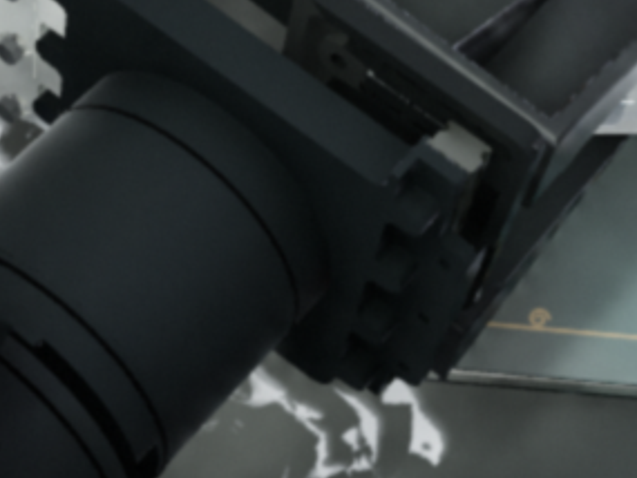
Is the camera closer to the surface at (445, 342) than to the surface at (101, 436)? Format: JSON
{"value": false}

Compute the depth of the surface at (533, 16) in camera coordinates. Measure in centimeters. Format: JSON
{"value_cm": 37.3}

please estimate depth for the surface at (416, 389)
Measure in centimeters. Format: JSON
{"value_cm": 46.9}

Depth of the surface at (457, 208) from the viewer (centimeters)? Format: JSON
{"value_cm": 34.2}

